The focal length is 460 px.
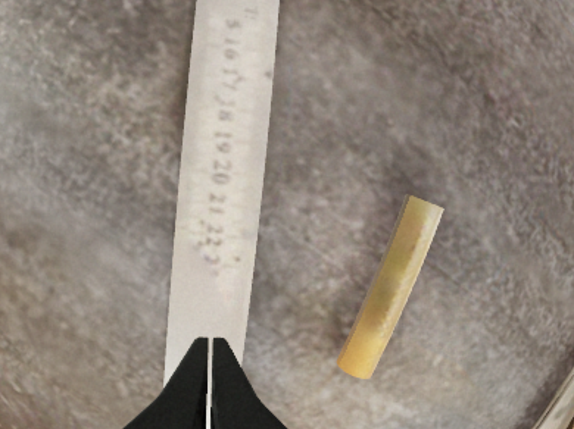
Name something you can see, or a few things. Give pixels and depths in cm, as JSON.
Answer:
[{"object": "yellowish short stick", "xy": [401, 271], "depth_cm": 14.5}, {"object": "brown handled scissors", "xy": [561, 416], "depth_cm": 17.3}]

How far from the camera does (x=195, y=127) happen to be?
0.14 metres

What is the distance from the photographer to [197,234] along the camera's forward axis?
0.15 m

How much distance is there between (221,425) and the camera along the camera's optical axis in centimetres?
6.7

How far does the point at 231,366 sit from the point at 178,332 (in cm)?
6.5

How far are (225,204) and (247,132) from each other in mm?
24

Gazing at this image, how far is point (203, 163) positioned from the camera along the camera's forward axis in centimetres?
14.2

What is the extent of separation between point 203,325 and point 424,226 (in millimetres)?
79

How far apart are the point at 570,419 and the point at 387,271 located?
0.425 feet

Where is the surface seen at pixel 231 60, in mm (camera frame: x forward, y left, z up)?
(138, 16, 48)

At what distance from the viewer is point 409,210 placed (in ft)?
0.48

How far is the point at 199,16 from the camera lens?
0.442ft

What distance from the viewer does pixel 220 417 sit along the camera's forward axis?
0.07 meters

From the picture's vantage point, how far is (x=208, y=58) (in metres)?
0.14

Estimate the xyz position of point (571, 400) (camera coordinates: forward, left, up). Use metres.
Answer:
(0.172, -0.132, -0.082)
